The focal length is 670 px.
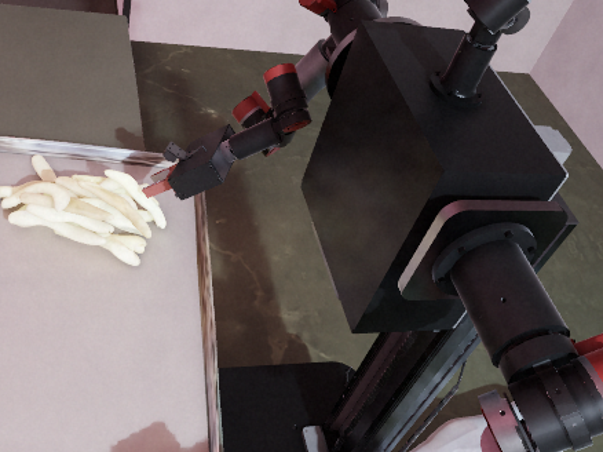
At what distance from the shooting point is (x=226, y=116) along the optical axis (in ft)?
9.772

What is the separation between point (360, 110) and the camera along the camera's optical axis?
90.2 centimetres

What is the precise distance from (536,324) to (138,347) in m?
0.641

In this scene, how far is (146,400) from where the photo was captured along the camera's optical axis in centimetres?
101.1

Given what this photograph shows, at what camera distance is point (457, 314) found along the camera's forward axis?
94.8 cm

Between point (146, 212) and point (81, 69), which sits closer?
point (146, 212)

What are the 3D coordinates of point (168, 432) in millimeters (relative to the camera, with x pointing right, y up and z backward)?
(-199, -309, -986)

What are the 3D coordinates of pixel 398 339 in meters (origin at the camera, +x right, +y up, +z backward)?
(0.194, -0.229, -1.365)

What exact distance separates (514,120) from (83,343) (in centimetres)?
71.2

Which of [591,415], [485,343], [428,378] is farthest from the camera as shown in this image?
[428,378]

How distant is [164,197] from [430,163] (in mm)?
713

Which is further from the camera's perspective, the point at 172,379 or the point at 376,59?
the point at 172,379

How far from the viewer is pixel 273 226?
2577 millimetres

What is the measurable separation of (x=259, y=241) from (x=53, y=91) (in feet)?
3.825

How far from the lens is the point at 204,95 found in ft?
9.977

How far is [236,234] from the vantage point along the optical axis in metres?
2.493

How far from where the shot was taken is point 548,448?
636 mm

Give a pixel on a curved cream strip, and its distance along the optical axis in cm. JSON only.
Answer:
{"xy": [135, 190], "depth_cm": 121.1}

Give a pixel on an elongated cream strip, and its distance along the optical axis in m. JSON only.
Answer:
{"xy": [28, 218], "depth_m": 1.132}
